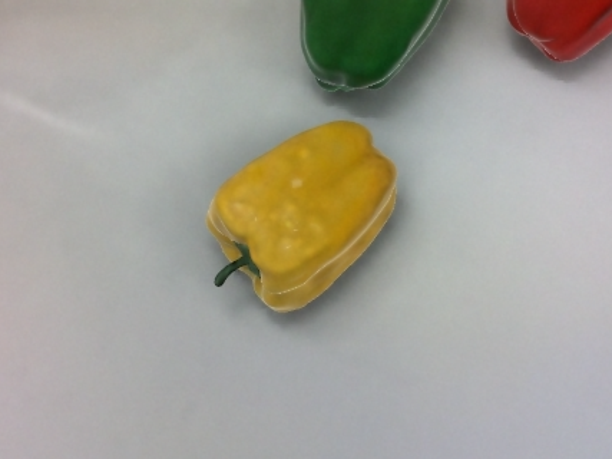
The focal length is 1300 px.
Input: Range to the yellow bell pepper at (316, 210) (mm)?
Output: 597 mm
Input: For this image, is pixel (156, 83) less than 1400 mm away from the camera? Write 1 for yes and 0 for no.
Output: 1
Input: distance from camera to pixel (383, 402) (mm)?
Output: 637 mm
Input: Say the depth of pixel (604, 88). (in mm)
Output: 642 mm
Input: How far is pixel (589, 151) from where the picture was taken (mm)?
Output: 638 mm
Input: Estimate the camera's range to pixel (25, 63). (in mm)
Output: 699 mm
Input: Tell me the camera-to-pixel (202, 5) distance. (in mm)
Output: 686 mm
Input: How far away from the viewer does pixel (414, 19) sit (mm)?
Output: 605 mm
